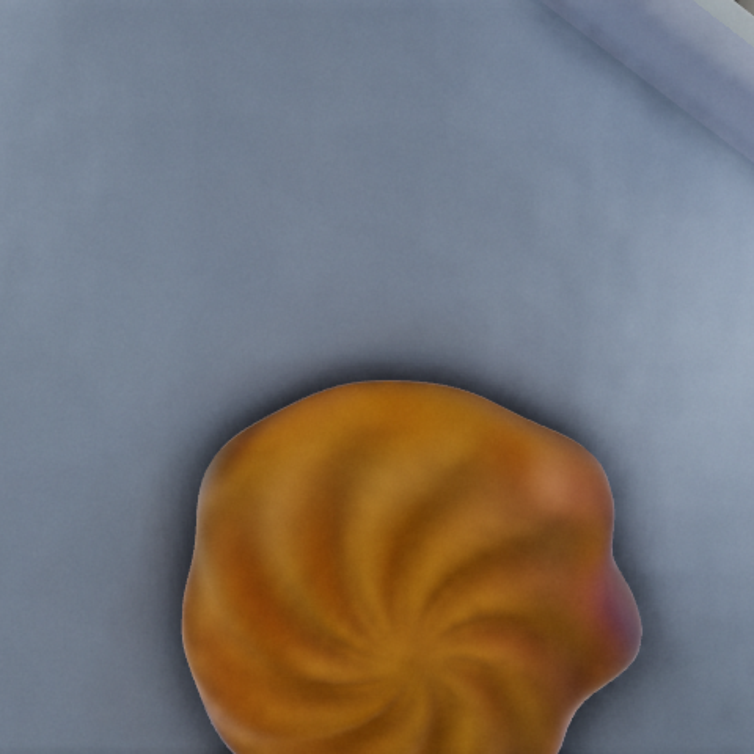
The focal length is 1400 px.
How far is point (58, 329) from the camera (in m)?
0.128
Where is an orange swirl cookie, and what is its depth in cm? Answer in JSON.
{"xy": [379, 550], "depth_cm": 12.0}
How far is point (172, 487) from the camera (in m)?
0.133
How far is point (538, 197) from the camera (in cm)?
12.5
